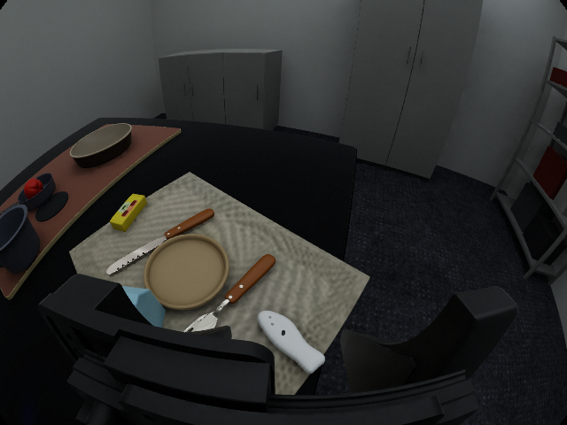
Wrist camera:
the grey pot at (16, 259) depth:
22.3 cm.
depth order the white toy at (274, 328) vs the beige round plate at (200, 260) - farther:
The beige round plate.
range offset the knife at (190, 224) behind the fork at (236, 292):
8.1 cm.
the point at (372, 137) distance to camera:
184.2 cm.
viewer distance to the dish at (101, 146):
54.1 cm.
